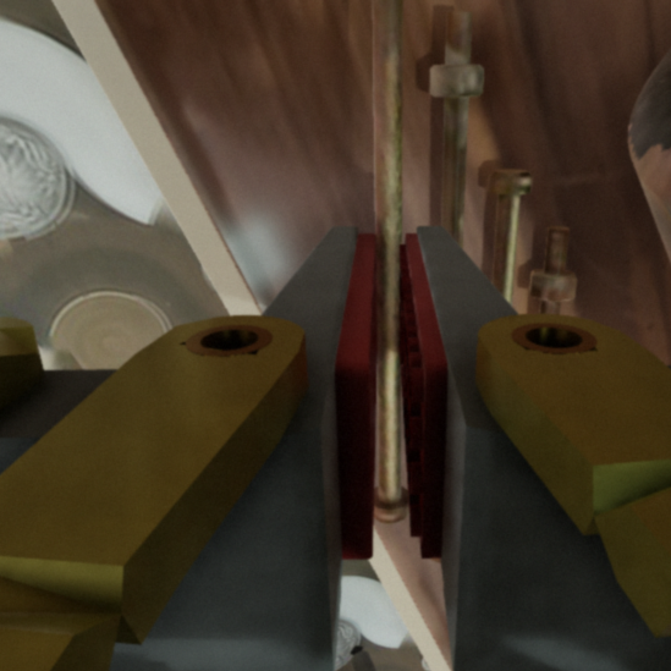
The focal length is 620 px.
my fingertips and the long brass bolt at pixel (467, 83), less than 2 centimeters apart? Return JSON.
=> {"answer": false}
